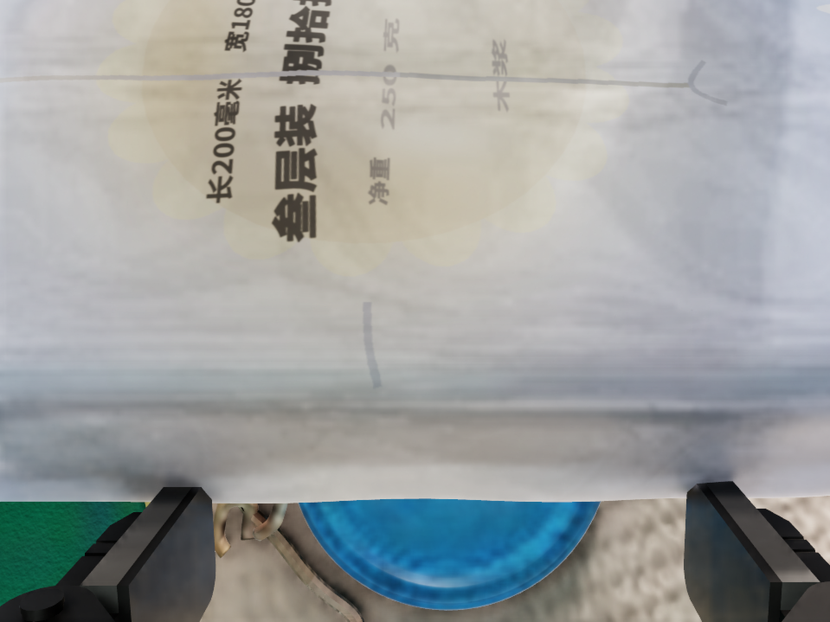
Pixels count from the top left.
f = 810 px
in-plane offset from the gripper axis to the thin string at <330, 595>:
Left: 3.8 centimetres, then down: 7.2 centimetres.
gripper approach offset of the thin string at <330, 595>:
9.6 centimetres.
